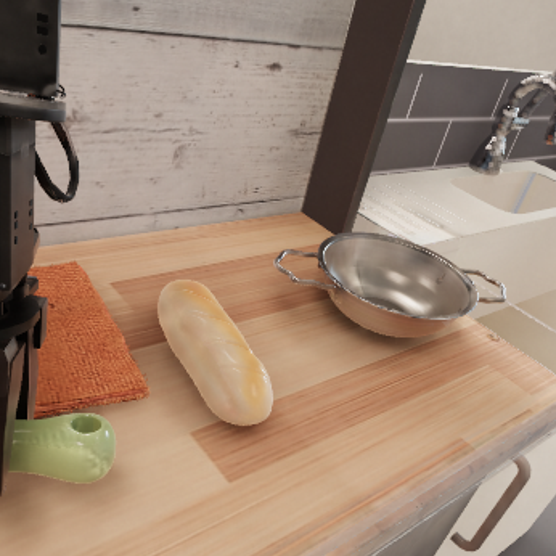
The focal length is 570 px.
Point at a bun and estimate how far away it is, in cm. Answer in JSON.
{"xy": [217, 359], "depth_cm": 24.6}
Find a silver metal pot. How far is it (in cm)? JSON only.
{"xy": [396, 278], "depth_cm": 37.7}
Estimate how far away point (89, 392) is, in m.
0.24
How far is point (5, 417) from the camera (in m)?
0.15
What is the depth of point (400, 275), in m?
0.38
